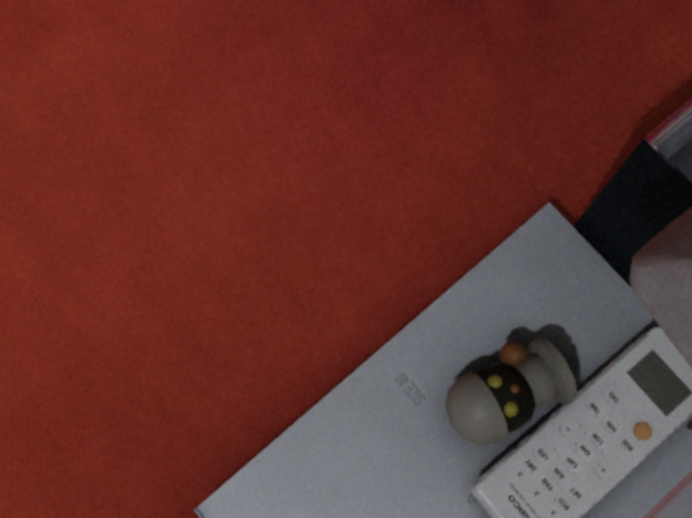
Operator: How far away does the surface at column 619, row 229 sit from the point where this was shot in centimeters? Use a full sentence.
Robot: The surface at column 619, row 229 has a depth from the camera of 45 centimetres.
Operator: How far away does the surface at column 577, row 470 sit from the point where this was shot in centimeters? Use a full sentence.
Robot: The surface at column 577, row 470 has a depth from the camera of 41 centimetres.
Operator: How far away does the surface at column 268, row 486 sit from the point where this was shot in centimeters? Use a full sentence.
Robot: The surface at column 268, row 486 has a depth from the camera of 42 centimetres.
